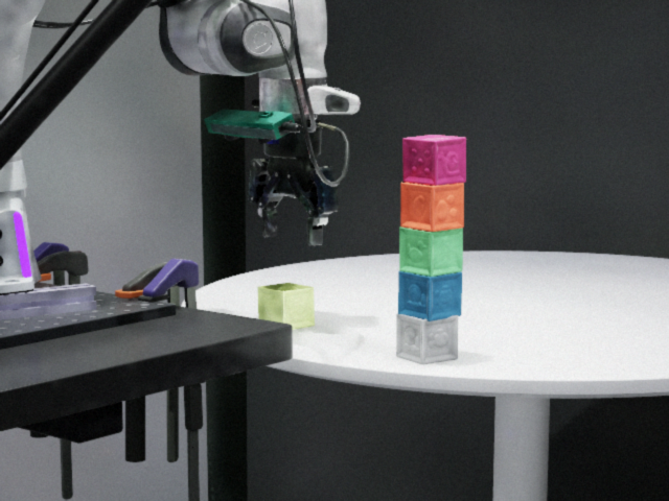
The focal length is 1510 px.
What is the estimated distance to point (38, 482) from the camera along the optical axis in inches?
120.03

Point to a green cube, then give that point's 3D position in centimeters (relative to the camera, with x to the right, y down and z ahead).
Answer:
(413, 254), at (9.4, 0.4, 178.8)

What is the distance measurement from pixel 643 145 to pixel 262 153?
0.948 meters

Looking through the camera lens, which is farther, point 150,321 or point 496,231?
point 496,231

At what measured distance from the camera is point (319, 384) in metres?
3.332

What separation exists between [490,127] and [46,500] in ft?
3.849

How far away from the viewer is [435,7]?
3014mm

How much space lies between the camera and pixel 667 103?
8.889ft

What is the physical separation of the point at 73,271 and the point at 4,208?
0.883ft

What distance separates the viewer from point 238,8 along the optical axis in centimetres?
185.3

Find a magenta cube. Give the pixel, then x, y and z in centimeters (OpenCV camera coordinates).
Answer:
[450,153], at (13.5, -11.3, 176.4)

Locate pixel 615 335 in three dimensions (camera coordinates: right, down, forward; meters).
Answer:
(0.364, 0.110, 1.952)

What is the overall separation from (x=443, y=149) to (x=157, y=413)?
1687 mm

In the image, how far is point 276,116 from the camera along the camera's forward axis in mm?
1870

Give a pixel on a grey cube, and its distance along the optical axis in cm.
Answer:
[412,337], 179.6 cm

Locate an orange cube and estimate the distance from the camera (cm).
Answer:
(436, 215), 176.1 cm

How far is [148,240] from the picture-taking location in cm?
322.4

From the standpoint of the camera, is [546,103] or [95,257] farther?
[95,257]

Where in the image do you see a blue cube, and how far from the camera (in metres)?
(445, 288), 1.789 metres

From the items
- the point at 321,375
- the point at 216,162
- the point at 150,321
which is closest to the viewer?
the point at 150,321

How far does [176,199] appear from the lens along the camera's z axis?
10.748ft

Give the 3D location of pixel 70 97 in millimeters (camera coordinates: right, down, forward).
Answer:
(-529, -307, 3021)
